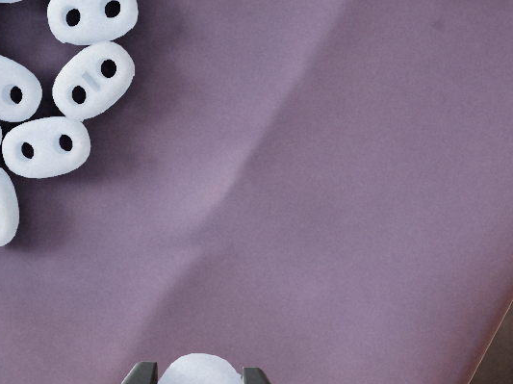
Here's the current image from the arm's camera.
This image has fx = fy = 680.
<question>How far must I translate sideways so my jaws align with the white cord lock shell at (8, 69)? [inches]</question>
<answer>Left by 2 inches.</answer>
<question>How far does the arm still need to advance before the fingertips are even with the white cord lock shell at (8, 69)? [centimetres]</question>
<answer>8 centimetres.</answer>
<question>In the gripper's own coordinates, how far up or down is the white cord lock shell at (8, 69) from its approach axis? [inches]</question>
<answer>Up by 1 inch.</answer>
